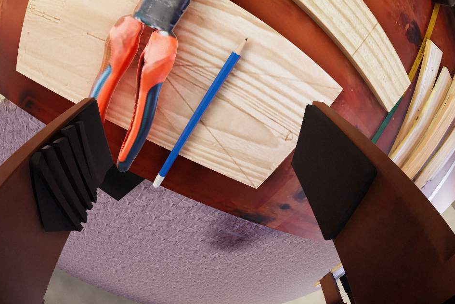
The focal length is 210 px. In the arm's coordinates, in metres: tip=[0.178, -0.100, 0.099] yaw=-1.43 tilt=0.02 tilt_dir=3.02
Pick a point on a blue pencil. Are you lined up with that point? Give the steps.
Blue pencil: at (203, 109)
Where the gripper would land: (206, 67)
Error right in the image ≈ -0.002 m
Error up in the image ≈ -0.034 m
Image right, in the arm's axes = (cos(yaw), sin(yaw)) = (cos(-1.43), sin(-1.43)) = (0.140, -0.990)
Image up, in the arm's axes = (-sin(yaw), cos(yaw)) = (0.990, 0.140)
Move = error right · image right + error up · image up = -0.002 · (0.140, -0.990) + (-0.034) · (0.990, 0.140) = (-0.034, -0.003) m
New position = tip + move = (0.178, -0.100) + (-0.034, -0.003) = (0.144, -0.103) m
Distance to move = √((-0.034)² + (-0.003)²) = 0.034 m
Lined up (within 0.02 m)? 0.034 ≥ 0.02, so no
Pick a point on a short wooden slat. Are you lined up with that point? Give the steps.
Short wooden slat: at (439, 130)
Where the gripper would land: (206, 67)
Error right in the image ≈ 0.351 m
Error up in the image ≈ -0.036 m
Image right, in the arm's axes = (cos(yaw), sin(yaw)) = (cos(-1.43), sin(-1.43)) = (0.140, -0.990)
Image up, in the arm's axes = (-sin(yaw), cos(yaw)) = (0.990, 0.140)
Move = error right · image right + error up · image up = 0.351 · (0.140, -0.990) + (-0.036) · (0.990, 0.140) = (0.014, -0.353) m
New position = tip + move = (0.178, -0.100) + (0.014, -0.353) = (0.192, -0.453) m
Distance to move = √(0.014² + (-0.353)²) = 0.353 m
Lined up (within 0.02 m)? 0.353 ≥ 0.02, so no
